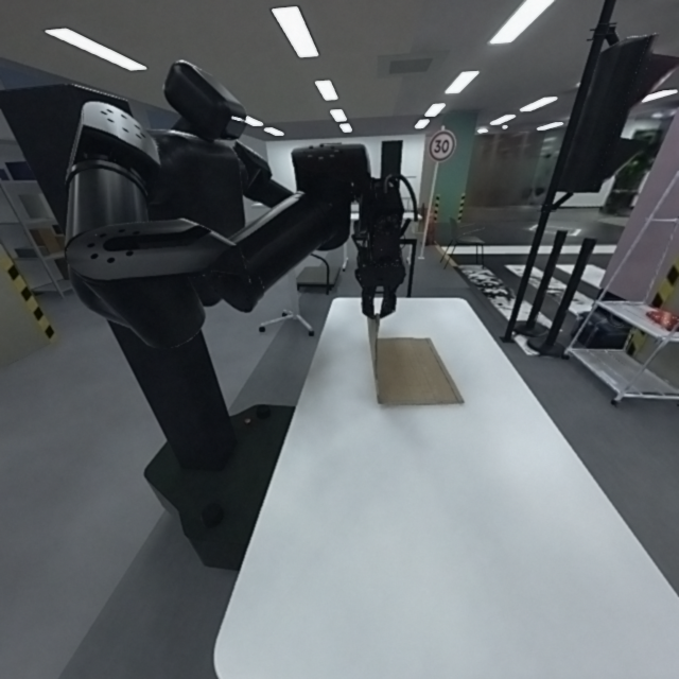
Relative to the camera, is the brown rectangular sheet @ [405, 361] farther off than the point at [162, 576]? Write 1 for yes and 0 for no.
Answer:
0
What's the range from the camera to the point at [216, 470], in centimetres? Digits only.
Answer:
107.8
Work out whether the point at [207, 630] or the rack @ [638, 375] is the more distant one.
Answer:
rack @ [638, 375]
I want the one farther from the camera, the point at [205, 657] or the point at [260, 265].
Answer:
point at [205, 657]
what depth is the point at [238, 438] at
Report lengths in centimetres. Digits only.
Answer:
121.7
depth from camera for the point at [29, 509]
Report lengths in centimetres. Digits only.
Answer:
129.9
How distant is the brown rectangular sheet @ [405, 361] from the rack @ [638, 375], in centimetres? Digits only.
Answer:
173.3
